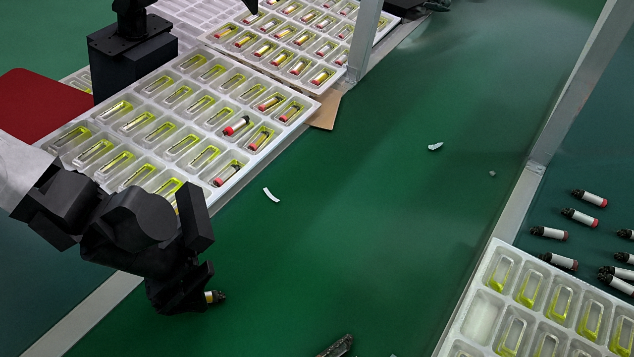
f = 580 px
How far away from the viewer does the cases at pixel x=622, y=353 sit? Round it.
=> Roughly 35 inches.
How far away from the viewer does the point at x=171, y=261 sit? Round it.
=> Roughly 29 inches.
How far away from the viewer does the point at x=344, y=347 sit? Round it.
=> Roughly 32 inches.
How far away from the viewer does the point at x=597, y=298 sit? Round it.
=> Roughly 38 inches.
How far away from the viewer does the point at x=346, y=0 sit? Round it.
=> Roughly 62 inches.
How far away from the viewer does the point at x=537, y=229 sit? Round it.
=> Roughly 42 inches.
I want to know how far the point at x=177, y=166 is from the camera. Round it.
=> 40 inches, roughly.
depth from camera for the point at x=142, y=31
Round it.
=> It's 51 inches away.
